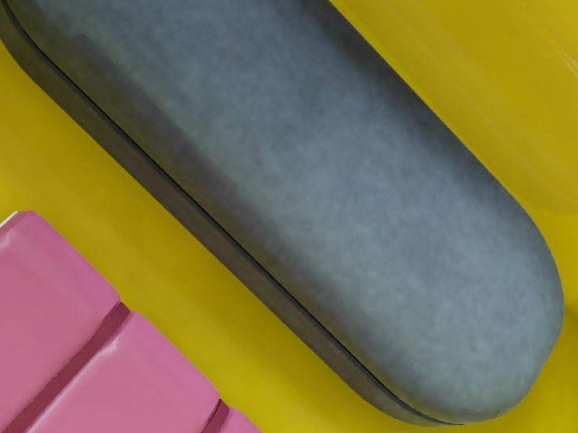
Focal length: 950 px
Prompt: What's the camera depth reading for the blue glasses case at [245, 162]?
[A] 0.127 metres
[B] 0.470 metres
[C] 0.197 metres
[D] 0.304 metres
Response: [C] 0.197 metres

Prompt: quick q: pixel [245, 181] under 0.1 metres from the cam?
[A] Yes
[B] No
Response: [B] No

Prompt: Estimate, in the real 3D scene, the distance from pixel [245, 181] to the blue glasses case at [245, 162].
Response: 0.004 metres

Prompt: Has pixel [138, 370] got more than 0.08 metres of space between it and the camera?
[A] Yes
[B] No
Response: [A] Yes

